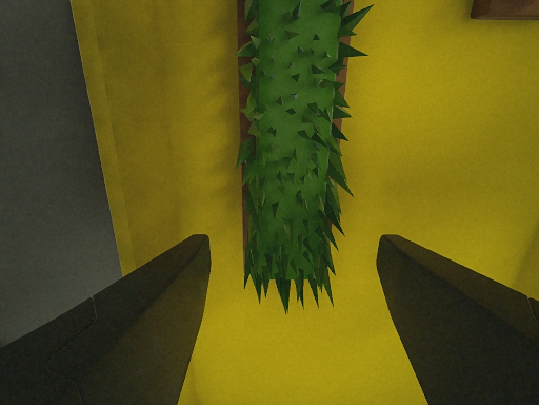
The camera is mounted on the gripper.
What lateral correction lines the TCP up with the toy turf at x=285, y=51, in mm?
3 left
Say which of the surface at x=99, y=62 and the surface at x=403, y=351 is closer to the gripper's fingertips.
surface at x=99, y=62
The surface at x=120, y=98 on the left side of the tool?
yes
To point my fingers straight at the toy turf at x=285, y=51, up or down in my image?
up
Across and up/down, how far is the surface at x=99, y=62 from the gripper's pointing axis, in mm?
47 left, 48 up
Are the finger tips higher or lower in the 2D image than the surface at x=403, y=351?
higher
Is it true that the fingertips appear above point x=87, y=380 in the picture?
yes
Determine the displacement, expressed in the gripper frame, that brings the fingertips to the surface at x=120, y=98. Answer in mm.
45 left, 39 up, 11 forward
